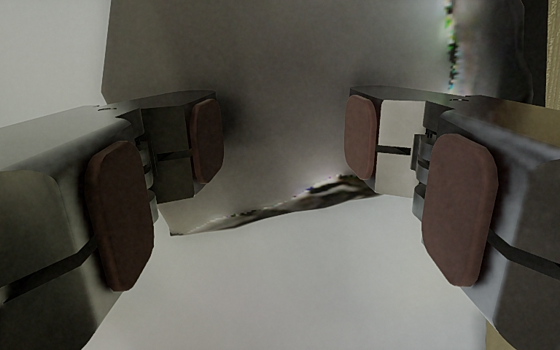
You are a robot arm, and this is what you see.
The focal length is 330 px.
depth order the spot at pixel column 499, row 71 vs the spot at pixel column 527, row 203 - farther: The spot at pixel column 499, row 71.
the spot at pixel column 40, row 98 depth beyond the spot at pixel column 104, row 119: 9.5 centimeters.
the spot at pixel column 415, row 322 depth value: 27.7 centimeters.
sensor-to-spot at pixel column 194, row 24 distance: 14.2 centimeters.
